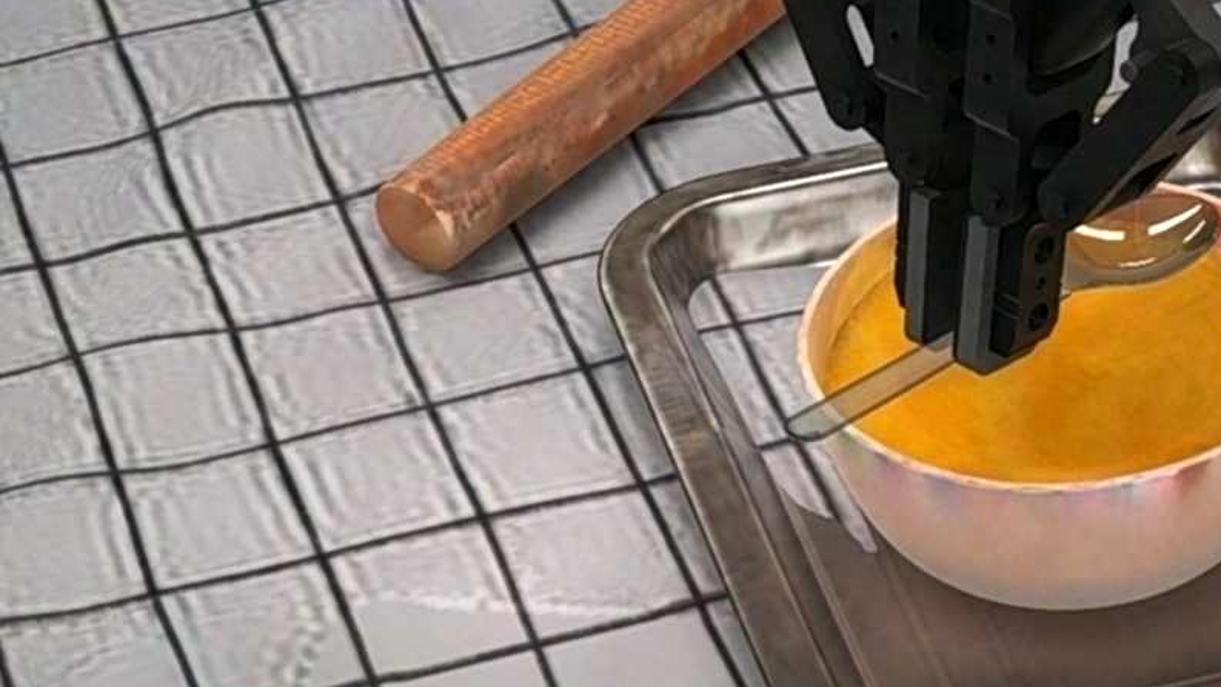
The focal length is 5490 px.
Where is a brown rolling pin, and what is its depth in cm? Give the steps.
Location: (504, 150)
Edges: (552, 57), (616, 141)
Apparent size = sqrt((616 - 552)^2 + (141 - 57)^2) = 106 px
Actual size: about 2.6 cm
Depth = focal length * actual size / apparent size = 5490 * 2.6 / 106 = 134.7 cm
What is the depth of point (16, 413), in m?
1.290
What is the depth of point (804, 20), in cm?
116.2
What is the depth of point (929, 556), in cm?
118.7
